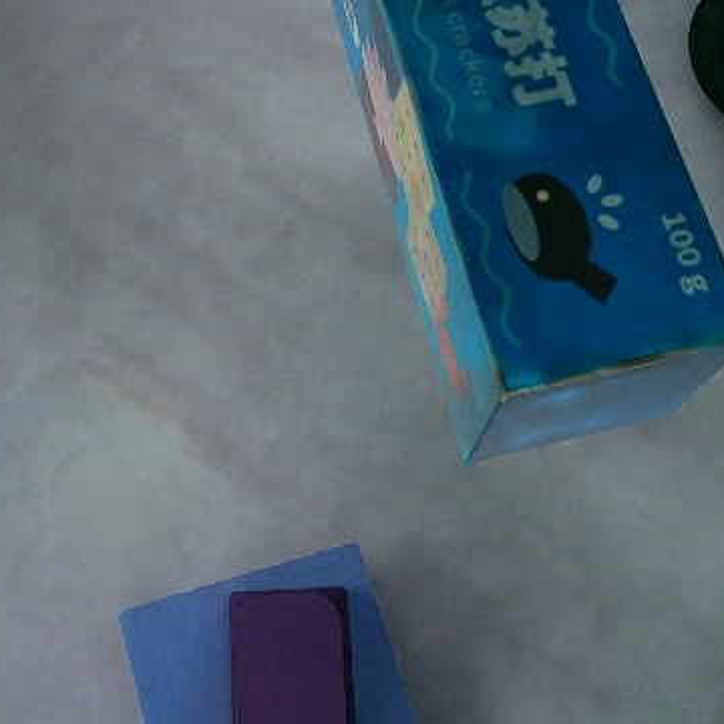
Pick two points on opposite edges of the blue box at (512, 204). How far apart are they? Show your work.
Physical size ≈ 6.8 cm
Edge pixels: (399, 237), (681, 156)
Apparent size = sqrt((681 - 399)^2 + (237 - 156)^2) = 293 px
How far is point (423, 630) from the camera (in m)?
0.35
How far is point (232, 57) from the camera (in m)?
0.42
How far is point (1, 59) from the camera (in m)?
0.43
